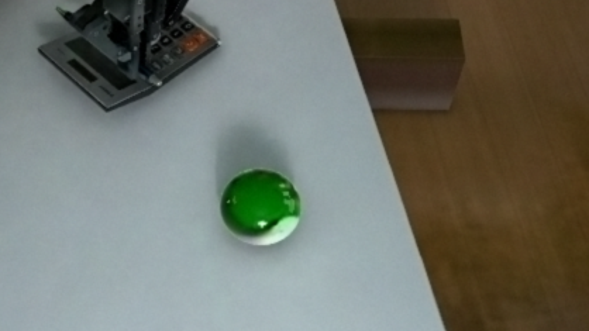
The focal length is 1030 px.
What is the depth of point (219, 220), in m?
0.88
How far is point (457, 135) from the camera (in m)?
1.81
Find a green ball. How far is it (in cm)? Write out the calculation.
Pixel: (248, 213)
Edge pixels: (220, 206), (301, 206)
Span in the image = 301 - 220 = 81 px
True span: about 6.6 cm
Depth = focal length * true span / span in the image = 1030 * 6.6 / 81 = 83.9 cm
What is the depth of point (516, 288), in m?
1.64
